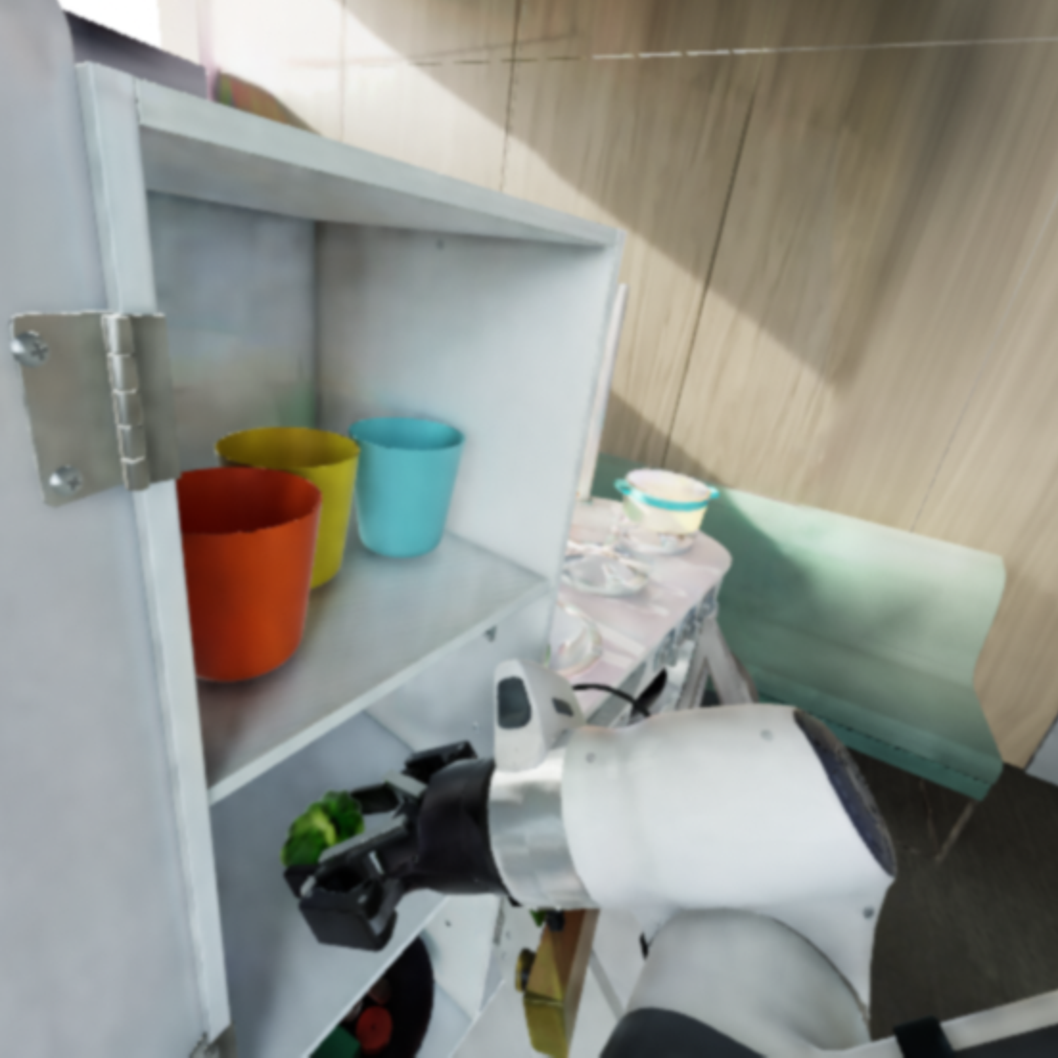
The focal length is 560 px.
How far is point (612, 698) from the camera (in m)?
0.568
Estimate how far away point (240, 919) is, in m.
0.390
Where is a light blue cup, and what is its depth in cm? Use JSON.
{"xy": [416, 453], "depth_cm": 34.7}
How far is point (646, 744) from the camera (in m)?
0.277
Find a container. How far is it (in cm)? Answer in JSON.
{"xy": [641, 499], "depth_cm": 81.9}
